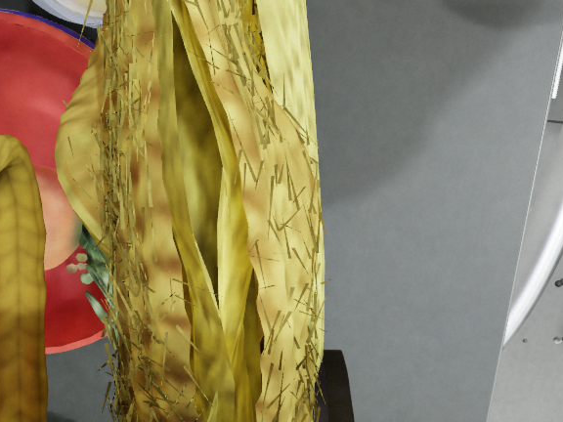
viewer distance to the spot at (200,228) (inches)	4
nearer the camera, the spot at (434,267) or the spot at (188,297)	spot at (188,297)
distance camera to the spot at (348,83) (inches)	12
estimated depth of the spot at (150,26) (inches)	3
